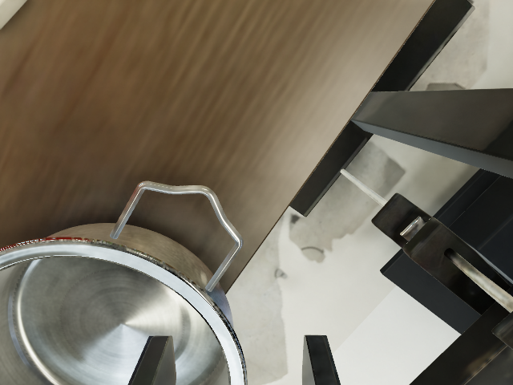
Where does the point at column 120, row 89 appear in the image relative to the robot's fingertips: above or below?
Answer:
In the image, the point at column 120, row 89 is above the robot's fingertips.
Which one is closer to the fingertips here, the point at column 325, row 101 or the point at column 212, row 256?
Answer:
The answer is the point at column 212, row 256.
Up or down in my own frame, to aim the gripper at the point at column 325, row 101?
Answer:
It's up.
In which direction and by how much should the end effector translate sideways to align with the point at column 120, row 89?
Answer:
Estimate: 38 mm left.
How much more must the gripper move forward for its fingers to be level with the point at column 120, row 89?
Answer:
17 mm along the approach axis.
